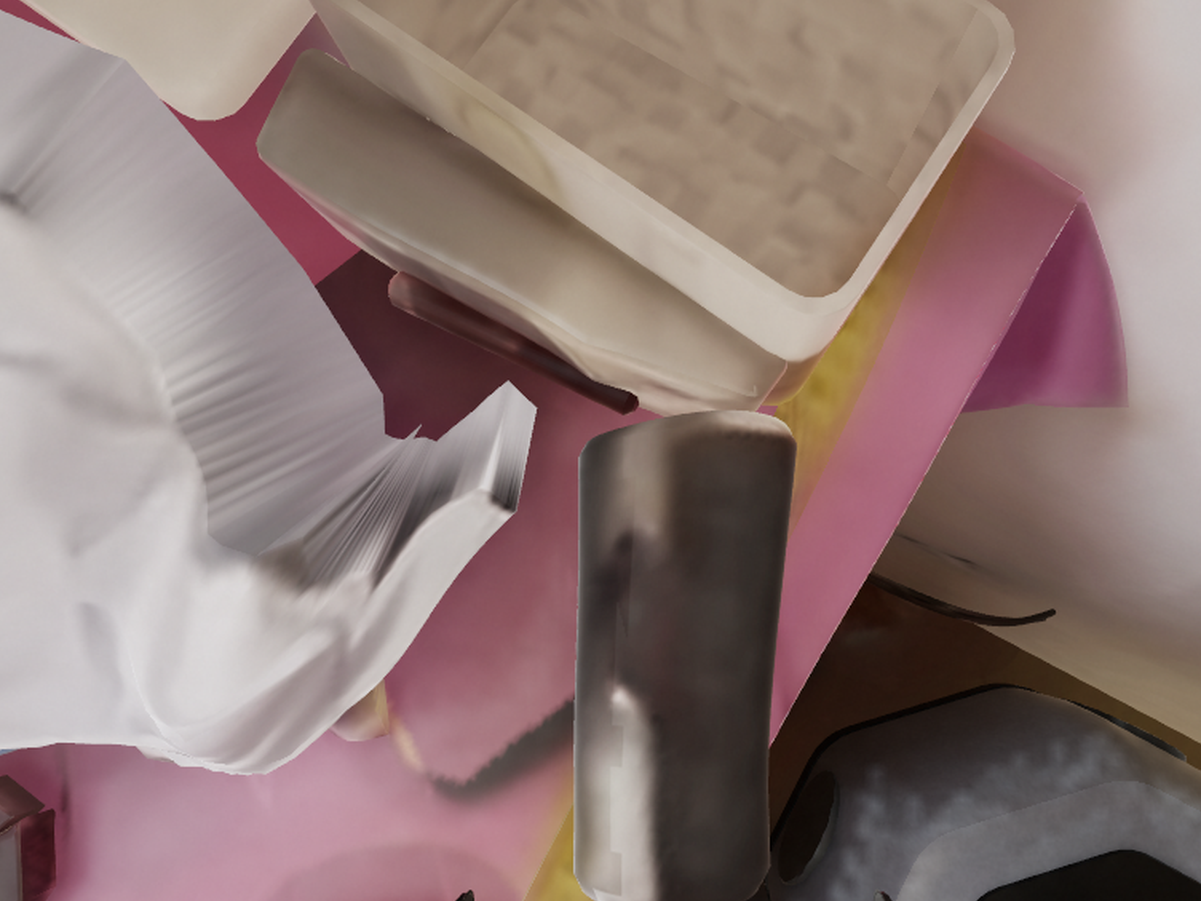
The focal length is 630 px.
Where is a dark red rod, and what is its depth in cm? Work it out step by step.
Position in the image: (441, 307)
Opposite edges: (390, 283), (631, 412)
Apparent size = sqrt((631 - 390)^2 + (412 - 283)^2) = 273 px
Real size: about 7.2 cm
Distance = focal length * real size / apparent size = 630 * 7.2 / 273 = 16.6 cm
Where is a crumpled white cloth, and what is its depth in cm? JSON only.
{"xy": [195, 515], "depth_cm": 10.5}
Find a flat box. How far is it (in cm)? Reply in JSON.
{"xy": [516, 281], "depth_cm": 14.0}
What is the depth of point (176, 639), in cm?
10.0
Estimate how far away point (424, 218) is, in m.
0.140
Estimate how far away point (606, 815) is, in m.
0.129
